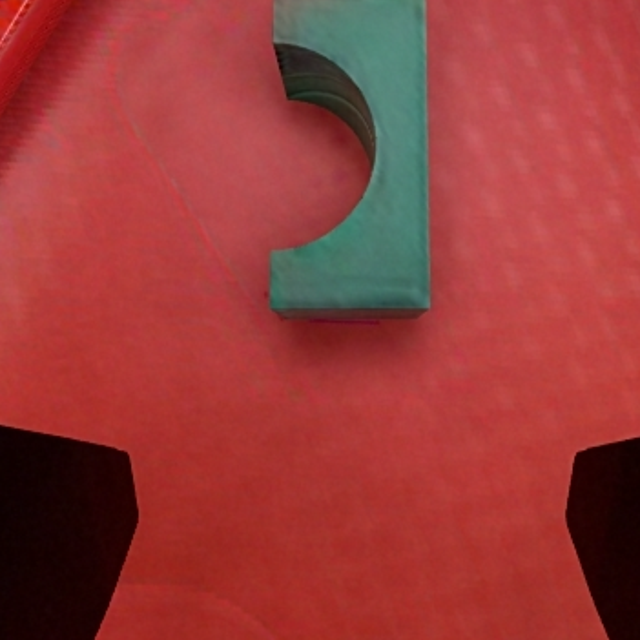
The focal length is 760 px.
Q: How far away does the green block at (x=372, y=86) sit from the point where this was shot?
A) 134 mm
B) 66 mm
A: A)
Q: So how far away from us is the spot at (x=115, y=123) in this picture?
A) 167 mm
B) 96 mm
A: A)
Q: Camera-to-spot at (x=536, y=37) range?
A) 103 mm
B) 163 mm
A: B)
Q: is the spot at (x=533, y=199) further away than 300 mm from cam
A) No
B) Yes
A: A)
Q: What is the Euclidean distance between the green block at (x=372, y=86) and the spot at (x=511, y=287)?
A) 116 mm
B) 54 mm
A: B)
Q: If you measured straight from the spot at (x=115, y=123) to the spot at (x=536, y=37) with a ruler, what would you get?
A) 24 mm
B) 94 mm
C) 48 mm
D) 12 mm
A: B)
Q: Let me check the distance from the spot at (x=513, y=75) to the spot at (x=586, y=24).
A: 20 mm
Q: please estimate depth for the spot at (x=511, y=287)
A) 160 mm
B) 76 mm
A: A)
